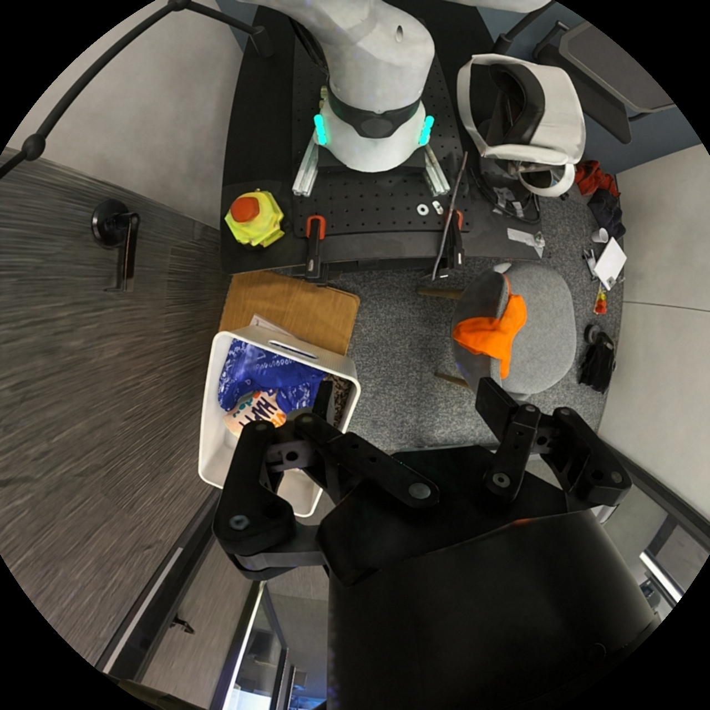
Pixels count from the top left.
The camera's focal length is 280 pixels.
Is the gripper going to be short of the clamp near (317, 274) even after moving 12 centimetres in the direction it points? yep
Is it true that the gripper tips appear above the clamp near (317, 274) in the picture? nope
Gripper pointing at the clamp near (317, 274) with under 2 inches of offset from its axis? nope
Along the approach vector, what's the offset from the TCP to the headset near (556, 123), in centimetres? 13.0 centimetres
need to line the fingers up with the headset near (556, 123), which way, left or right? right
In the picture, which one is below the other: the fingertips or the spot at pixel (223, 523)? the spot at pixel (223, 523)
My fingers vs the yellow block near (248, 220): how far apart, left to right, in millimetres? left: 182 millimetres
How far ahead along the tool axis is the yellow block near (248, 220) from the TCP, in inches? 9.4 inches
